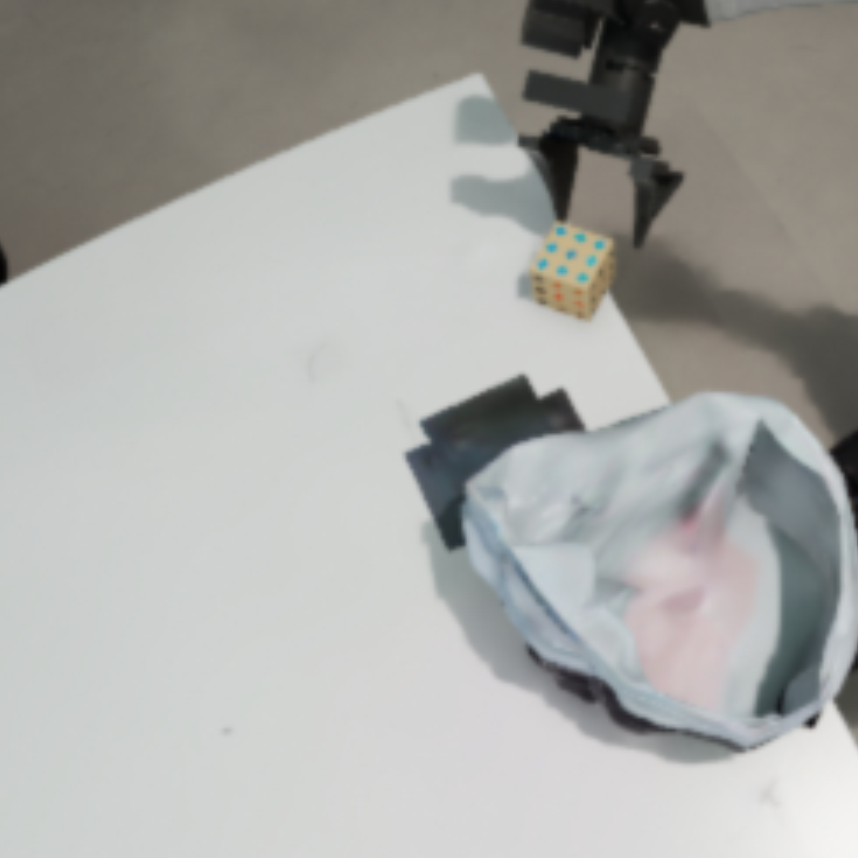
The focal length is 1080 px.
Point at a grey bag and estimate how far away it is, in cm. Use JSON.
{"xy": [614, 569], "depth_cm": 88.3}
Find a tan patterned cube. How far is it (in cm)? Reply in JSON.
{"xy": [558, 281], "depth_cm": 95.1}
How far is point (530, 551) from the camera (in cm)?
75.5
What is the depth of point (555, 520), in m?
0.840
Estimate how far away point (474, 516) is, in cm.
79.5
